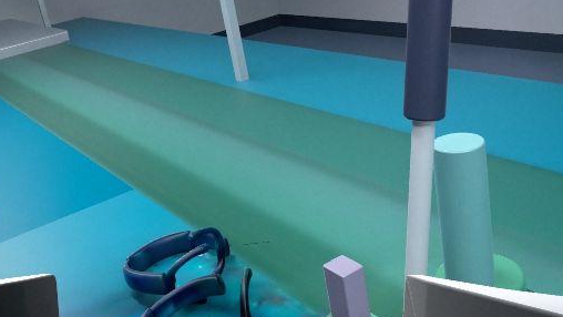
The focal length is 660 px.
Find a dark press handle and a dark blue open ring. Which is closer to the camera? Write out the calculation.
Dark press handle: pixel (427, 29), depth ~ 32.6 cm
Dark blue open ring: pixel (197, 242), depth ~ 103.2 cm
Depths: 32.6 < 103.2
Closer to the camera: dark press handle
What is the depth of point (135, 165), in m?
1.466
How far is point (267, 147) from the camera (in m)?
1.421
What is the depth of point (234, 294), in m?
0.909
